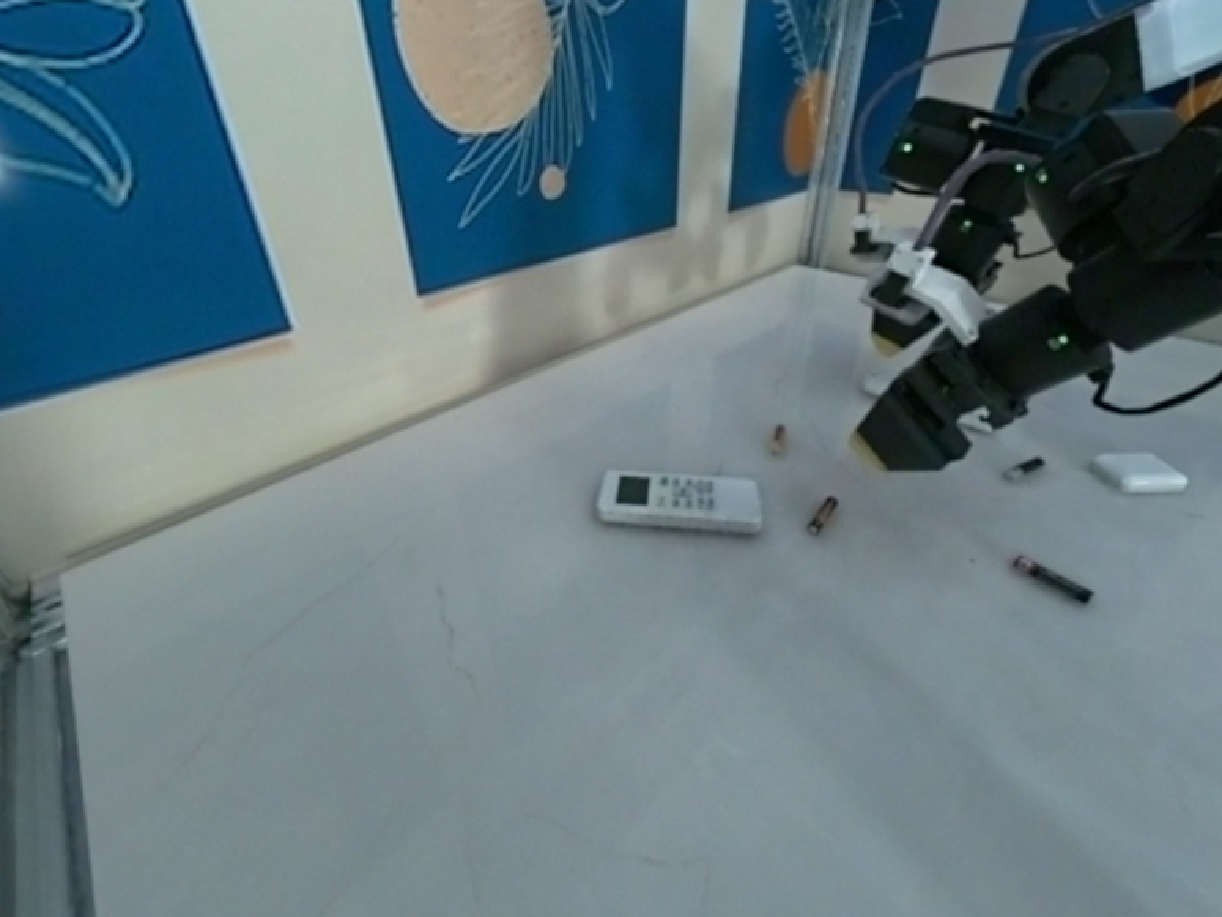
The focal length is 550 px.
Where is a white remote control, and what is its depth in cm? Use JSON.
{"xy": [621, 497], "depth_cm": 45.6}
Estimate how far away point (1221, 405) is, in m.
0.569
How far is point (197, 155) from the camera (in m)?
0.413
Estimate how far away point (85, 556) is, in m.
0.450
